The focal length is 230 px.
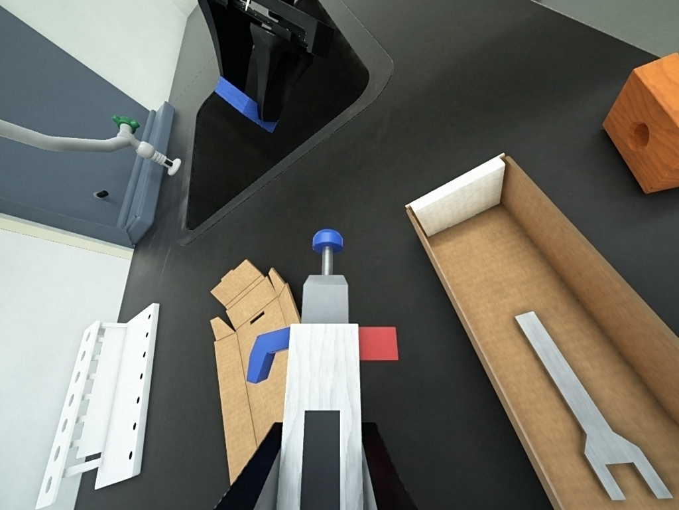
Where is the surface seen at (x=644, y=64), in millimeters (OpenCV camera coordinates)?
(220, -137, 163)

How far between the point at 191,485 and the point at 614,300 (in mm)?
398

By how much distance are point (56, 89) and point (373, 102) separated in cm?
85.7

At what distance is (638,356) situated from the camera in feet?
0.365

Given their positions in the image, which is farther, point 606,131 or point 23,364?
point 23,364

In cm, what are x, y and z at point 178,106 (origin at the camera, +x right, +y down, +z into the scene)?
(-58.3, -53.8, 81.9)

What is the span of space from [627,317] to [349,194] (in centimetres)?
22.6

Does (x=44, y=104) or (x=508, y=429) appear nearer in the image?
(x=508, y=429)

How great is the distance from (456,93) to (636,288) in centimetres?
22.1

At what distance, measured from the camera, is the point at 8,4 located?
1.942ft

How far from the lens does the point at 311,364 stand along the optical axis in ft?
0.268

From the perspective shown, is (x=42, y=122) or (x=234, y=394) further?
(x=42, y=122)

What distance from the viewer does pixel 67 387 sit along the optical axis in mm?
391

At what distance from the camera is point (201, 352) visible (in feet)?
1.019

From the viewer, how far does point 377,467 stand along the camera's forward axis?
2.56 inches

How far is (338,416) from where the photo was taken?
76mm

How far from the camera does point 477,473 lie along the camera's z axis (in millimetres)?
139
